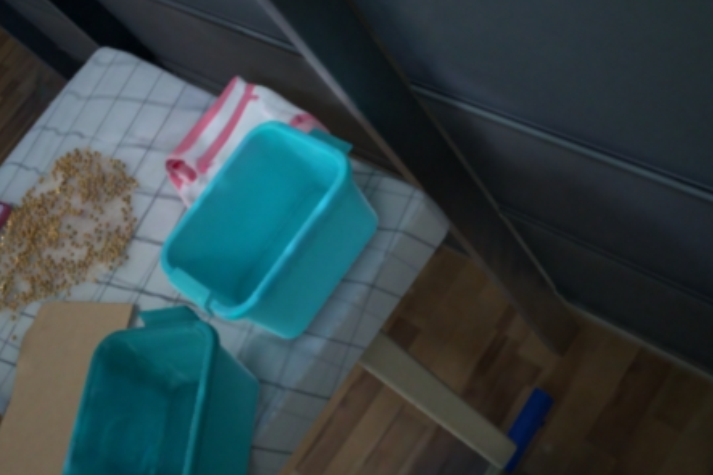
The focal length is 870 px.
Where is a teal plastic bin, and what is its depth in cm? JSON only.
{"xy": [284, 190], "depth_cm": 92.9}
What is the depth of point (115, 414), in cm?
82.8
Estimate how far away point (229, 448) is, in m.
0.785
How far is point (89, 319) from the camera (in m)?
1.002
